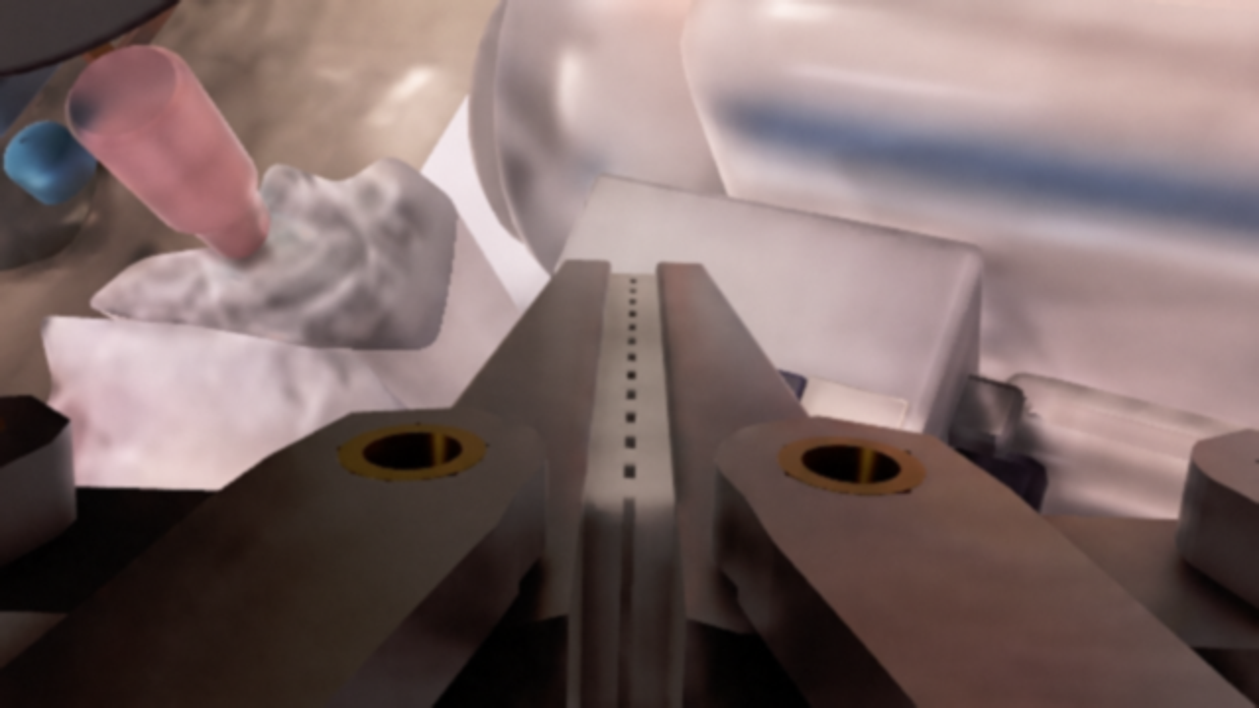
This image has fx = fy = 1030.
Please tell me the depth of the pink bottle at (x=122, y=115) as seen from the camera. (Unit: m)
approximately 0.276 m
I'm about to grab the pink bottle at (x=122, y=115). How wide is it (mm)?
approximately 34 mm
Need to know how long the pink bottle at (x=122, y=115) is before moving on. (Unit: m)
approximately 0.075 m
